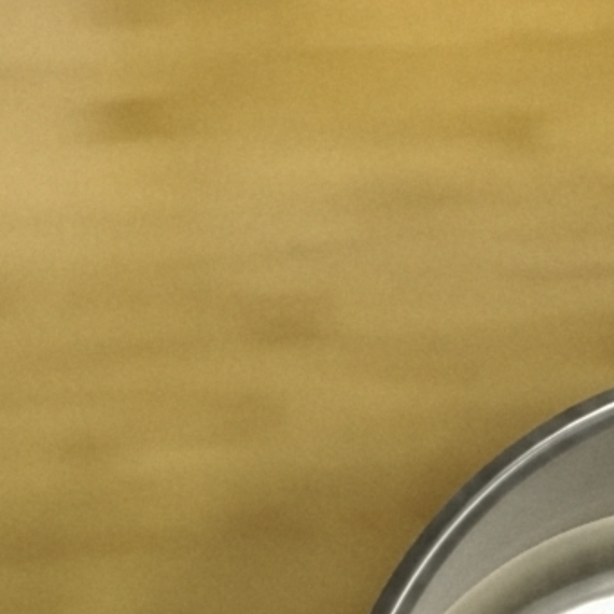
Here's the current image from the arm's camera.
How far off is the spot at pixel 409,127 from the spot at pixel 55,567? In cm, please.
Estimated: 9.4 cm.

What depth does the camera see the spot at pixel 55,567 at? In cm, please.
About 23.1 cm from the camera.

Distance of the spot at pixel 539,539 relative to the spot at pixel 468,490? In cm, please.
Estimated: 4.1 cm.

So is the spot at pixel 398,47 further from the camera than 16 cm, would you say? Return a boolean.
True

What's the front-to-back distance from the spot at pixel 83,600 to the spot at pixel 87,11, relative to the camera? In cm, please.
Roughly 4.8 cm.

